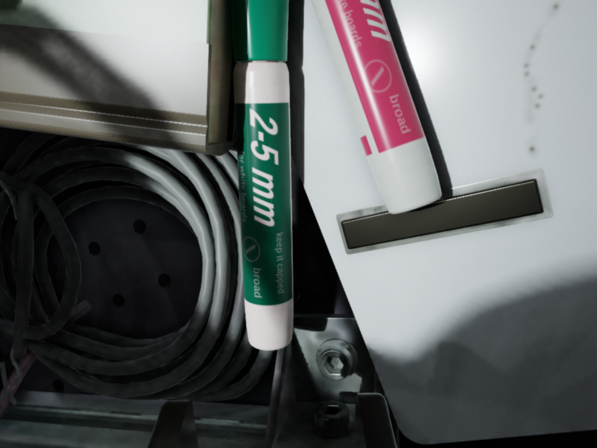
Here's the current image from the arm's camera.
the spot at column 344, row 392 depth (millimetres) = 188
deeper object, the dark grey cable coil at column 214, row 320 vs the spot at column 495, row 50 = dark grey cable coil at column 214, row 320
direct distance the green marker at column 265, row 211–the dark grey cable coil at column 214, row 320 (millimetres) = 51
